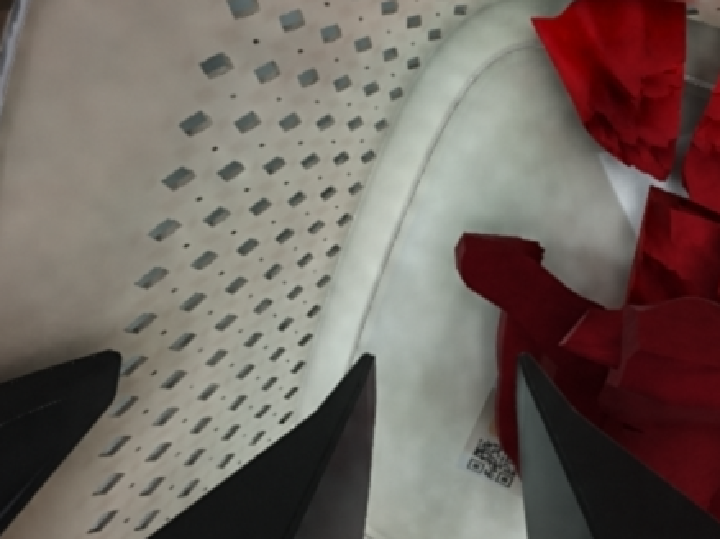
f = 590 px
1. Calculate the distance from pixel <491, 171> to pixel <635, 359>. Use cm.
10.5 cm
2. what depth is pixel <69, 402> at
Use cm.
12.1 cm
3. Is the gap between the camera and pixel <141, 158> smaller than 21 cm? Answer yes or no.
Yes
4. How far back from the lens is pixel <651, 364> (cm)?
10.5 cm
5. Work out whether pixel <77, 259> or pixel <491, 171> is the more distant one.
Pixel <491, 171>
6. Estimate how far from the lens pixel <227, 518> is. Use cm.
8.1 cm
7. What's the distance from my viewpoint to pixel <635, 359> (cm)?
10.7 cm
